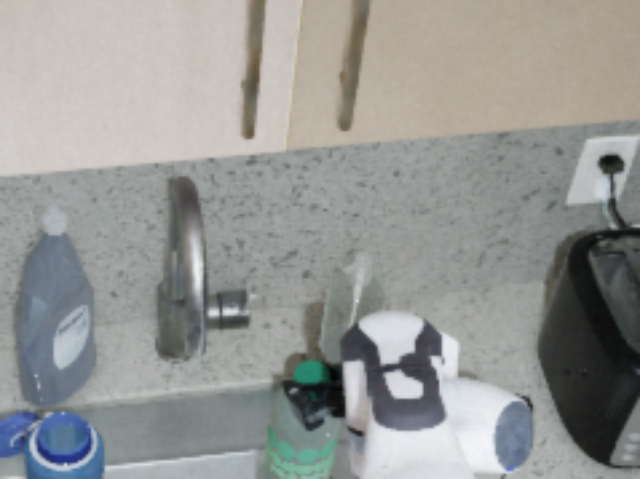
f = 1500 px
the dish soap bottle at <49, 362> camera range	5.9 feet
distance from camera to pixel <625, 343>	5.8 feet
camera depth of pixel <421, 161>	6.1 feet
